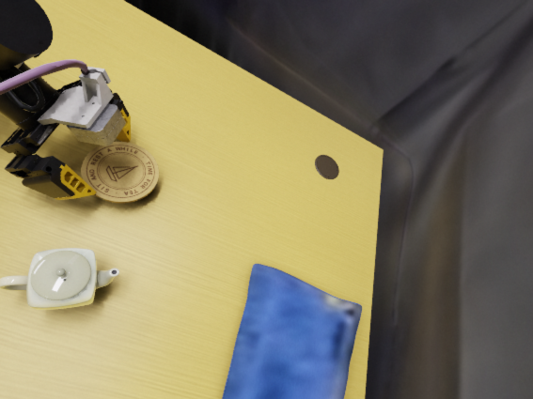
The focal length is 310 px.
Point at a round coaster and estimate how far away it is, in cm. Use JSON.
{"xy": [134, 180], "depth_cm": 43.8}
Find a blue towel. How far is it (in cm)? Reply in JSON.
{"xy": [296, 364], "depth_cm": 44.4}
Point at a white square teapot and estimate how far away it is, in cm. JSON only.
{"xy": [34, 299], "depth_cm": 31.5}
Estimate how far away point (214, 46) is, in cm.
147.0
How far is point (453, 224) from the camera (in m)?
0.508
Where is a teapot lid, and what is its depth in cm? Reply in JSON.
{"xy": [55, 280], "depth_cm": 31.9}
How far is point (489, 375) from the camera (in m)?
0.332
